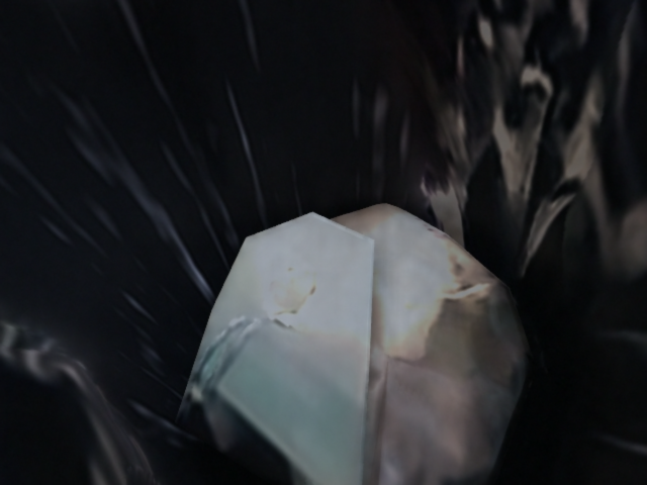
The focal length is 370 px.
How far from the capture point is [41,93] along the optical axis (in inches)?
4.93

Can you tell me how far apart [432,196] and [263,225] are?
0.09 m

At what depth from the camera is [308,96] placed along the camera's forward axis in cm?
17.0

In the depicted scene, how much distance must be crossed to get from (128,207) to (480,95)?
5.81 inches

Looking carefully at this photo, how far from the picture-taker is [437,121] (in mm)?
159

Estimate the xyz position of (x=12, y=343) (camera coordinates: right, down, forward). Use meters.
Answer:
(-0.089, 0.029, 0.106)

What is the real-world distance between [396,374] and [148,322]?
4.48 inches

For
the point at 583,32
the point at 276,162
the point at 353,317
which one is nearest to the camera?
the point at 583,32

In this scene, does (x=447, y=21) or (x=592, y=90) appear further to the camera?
(x=447, y=21)

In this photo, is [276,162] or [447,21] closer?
[447,21]

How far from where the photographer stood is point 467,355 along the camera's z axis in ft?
0.46

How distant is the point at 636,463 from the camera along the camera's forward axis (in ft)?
0.27

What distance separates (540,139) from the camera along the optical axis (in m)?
0.13

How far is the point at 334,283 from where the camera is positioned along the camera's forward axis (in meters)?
0.16

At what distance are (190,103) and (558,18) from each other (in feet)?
0.44

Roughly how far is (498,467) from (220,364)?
0.10m

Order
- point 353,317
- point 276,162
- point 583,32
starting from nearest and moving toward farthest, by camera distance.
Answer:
1. point 583,32
2. point 353,317
3. point 276,162

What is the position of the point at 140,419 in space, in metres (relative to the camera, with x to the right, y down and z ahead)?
(-0.074, 0.071, 0.150)

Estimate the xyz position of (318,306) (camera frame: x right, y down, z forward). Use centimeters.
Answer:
(-0.2, 2.7, 15.6)

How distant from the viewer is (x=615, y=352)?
10.5cm

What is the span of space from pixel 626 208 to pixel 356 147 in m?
0.11

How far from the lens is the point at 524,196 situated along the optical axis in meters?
0.14
